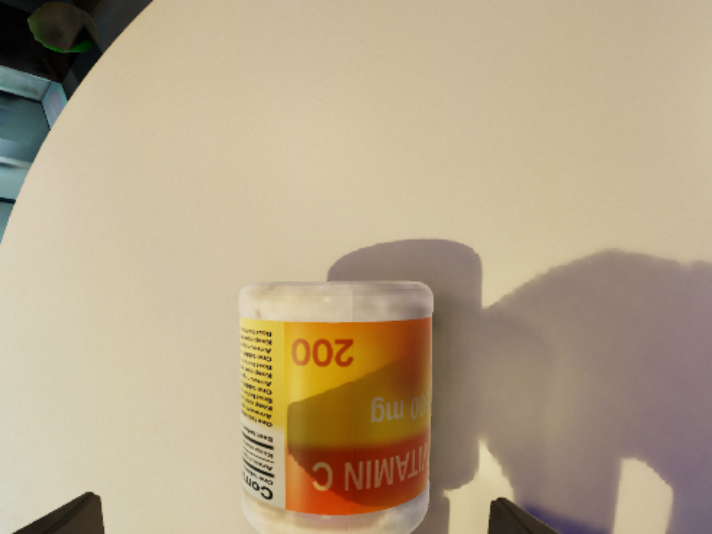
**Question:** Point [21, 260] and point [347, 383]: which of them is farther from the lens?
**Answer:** Point [21, 260].

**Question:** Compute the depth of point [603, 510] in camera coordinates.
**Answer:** Maybe 129 mm.

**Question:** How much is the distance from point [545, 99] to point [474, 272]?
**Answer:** Roughly 57 mm.

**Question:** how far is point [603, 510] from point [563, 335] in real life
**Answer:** Just about 55 mm.

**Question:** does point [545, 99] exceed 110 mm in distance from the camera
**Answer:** yes

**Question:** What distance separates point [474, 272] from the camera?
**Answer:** It's 155 mm away.

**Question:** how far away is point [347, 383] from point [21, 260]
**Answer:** Close to 329 mm.

